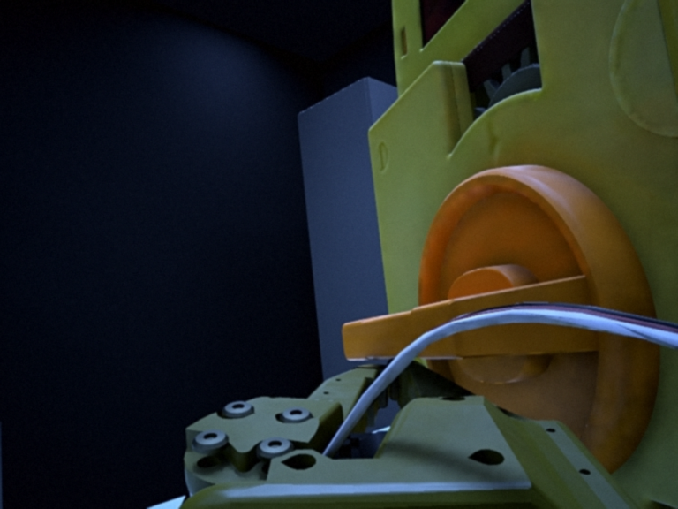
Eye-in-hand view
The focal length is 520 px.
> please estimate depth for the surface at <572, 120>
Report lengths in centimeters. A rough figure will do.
13cm
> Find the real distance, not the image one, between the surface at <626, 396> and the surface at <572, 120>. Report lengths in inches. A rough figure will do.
3in
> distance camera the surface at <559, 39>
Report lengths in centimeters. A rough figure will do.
13cm
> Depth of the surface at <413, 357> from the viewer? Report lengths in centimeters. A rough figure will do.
7cm
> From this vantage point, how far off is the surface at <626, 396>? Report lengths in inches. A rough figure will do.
4in
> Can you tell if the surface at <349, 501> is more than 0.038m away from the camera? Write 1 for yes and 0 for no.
1
